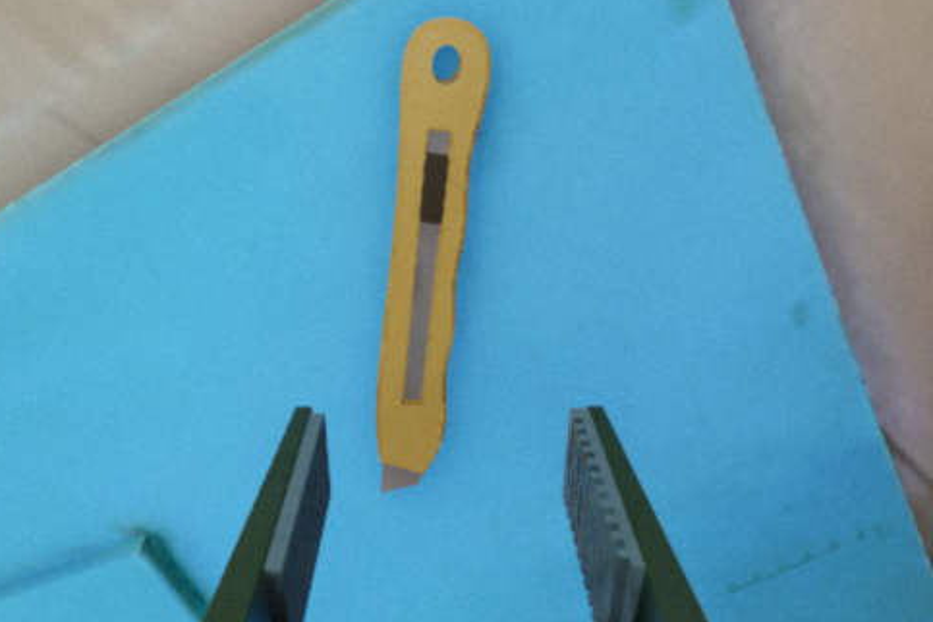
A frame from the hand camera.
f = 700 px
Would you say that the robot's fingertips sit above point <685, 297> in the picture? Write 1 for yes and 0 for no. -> 0.
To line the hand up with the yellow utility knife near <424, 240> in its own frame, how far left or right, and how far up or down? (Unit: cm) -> 0.6 cm to the left, 3.4 cm up.
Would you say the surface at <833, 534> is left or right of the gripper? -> Right.
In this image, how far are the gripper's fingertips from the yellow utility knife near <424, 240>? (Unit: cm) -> 5.9 cm.
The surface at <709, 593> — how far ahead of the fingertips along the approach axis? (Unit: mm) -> 63 mm.
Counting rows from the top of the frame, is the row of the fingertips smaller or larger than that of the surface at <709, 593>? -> Smaller.
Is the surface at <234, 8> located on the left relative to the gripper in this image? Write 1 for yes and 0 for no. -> 1
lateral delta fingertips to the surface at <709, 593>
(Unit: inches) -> 3.9 in to the right.
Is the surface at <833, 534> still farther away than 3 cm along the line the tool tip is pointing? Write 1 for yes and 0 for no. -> 1
